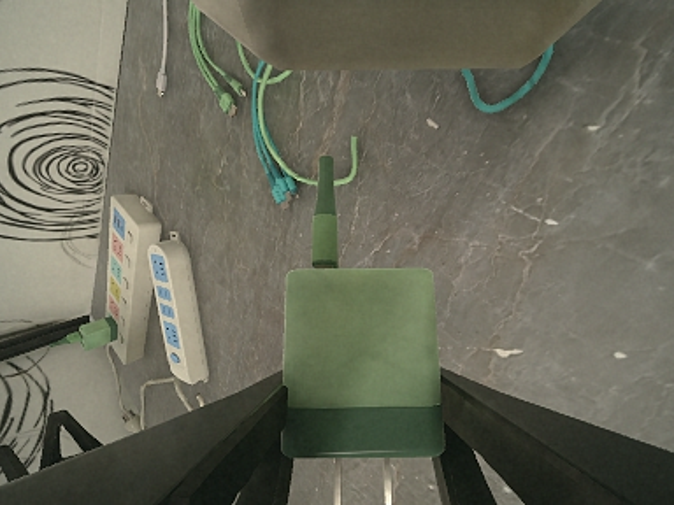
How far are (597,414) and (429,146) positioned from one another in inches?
7.21

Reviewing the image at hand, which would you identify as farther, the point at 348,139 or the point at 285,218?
the point at 285,218

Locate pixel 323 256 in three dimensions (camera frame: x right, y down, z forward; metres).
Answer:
(-0.004, 0.001, 0.091)

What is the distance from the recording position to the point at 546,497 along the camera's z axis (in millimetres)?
38

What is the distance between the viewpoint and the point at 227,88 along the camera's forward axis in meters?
0.308

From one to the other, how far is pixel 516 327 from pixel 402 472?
0.174 m

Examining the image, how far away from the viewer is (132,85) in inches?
16.20

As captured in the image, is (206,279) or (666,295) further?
(206,279)

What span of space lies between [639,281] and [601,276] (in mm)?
15

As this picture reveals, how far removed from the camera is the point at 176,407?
0.557m

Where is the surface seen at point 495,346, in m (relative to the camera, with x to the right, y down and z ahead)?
(0.102, 0.060, 0.206)

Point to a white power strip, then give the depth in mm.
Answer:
[123,265], 475 mm

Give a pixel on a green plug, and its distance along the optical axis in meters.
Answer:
(376,330), 0.081 meters

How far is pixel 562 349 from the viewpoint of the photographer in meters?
0.183

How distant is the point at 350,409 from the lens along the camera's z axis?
0.253ft

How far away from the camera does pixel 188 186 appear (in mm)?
385

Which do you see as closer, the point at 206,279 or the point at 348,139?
the point at 348,139

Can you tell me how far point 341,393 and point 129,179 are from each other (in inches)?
20.22

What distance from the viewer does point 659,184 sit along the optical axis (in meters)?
0.145
